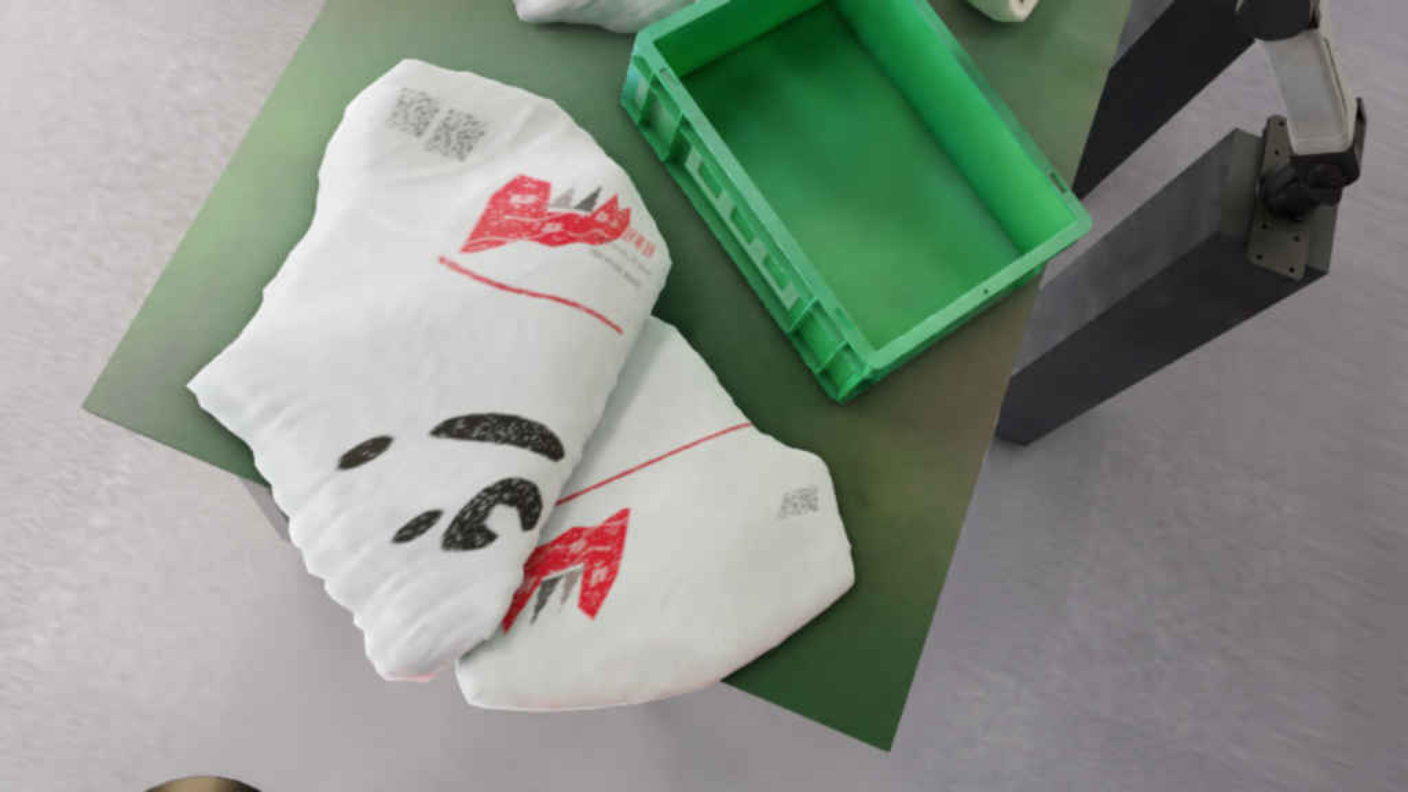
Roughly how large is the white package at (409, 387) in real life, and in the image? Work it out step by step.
Actual span ≈ 49.1 cm
Opposite edges: (306, 568), (567, 115)
Apparent span = √((567 - 306)² + (568 - 115)²) = 523 px
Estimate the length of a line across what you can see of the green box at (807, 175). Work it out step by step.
Actual span ≈ 31.1 cm
Opposite edges: (718, 239), (970, 59)
Apparent span = √((970 - 718)² + (239 - 59)²) = 310 px
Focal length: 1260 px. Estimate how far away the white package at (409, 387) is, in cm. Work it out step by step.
Distance = focal length × actual span / apparent span = 1260 × 49.1 / 523 = 118.3 cm
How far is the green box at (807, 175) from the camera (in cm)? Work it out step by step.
Distance = focal length × actual span / apparent span = 1260 × 31.1 / 310 = 126.4 cm
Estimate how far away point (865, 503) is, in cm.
124.5
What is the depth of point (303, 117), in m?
1.248
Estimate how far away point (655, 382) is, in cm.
120.3
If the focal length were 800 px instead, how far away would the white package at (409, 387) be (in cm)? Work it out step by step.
Distance = focal length × actual span / apparent span = 800 × 49.1 / 523 = 75.1 cm
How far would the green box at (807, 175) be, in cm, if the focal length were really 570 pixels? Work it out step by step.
Distance = focal length × actual span / apparent span = 570 × 31.1 / 310 = 57.2 cm
